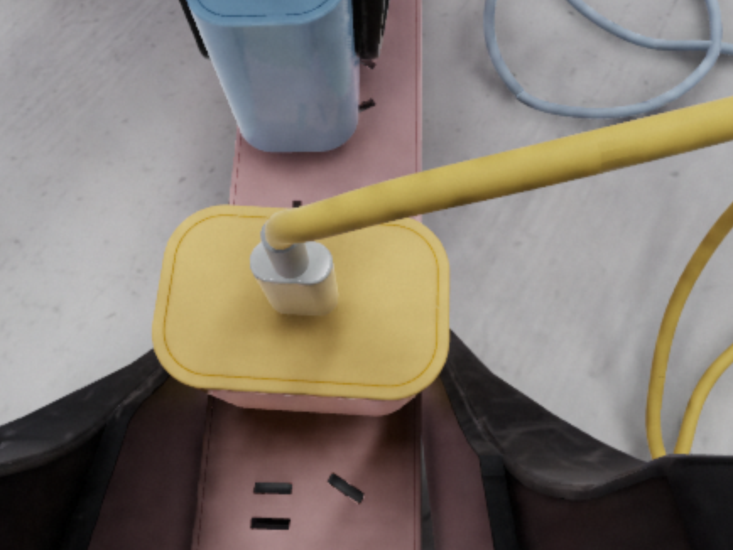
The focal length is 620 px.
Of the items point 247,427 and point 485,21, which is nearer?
point 247,427

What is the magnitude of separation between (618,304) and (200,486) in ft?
0.388

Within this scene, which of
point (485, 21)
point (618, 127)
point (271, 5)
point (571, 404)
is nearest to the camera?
point (618, 127)

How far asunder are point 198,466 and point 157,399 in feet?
0.110

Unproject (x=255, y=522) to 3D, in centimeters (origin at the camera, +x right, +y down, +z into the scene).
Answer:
(-2.3, 5.0, 13.0)

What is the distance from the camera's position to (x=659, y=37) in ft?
0.684

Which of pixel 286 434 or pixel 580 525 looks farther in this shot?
pixel 286 434

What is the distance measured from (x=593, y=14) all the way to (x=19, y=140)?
0.636ft

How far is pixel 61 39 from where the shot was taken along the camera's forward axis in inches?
8.24

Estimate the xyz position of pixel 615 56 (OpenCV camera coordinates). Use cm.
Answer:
(8.3, -7.3, 20.6)

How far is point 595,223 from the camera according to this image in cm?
18.3

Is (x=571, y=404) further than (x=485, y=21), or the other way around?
(x=485, y=21)

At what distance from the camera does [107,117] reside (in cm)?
19.7

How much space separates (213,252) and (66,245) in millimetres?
109

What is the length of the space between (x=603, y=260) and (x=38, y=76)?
0.624 ft

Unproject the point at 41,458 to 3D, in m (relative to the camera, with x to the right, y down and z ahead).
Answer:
(-0.036, 0.020, 0.070)

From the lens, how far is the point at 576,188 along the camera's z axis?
0.615 feet

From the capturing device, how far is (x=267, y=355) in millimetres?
89

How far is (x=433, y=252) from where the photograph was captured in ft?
0.309

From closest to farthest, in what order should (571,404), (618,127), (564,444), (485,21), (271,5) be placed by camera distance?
(618,127)
(564,444)
(271,5)
(571,404)
(485,21)

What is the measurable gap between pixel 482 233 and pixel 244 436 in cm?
9.1

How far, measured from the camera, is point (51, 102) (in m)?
0.200

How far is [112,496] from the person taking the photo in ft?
0.272
